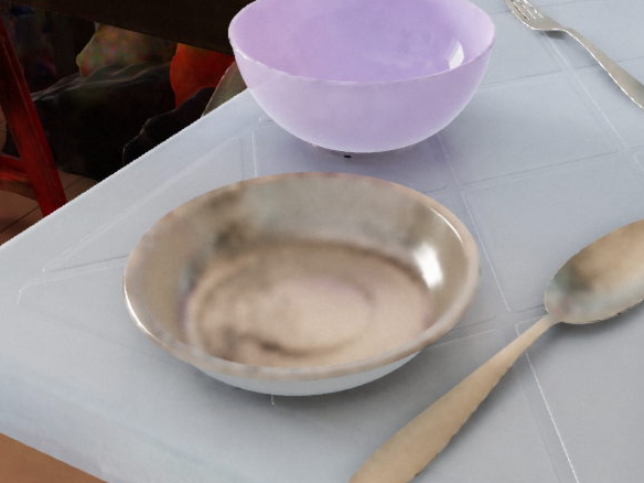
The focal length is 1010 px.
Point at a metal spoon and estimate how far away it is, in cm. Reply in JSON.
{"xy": [615, 266], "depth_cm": 49.4}
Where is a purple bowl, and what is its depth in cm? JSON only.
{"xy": [329, 66], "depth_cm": 64.3}
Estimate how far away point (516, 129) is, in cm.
61.9
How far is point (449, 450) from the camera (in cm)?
38.8
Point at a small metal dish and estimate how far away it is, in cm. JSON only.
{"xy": [279, 319], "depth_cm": 44.7}
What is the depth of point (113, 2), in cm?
95.9
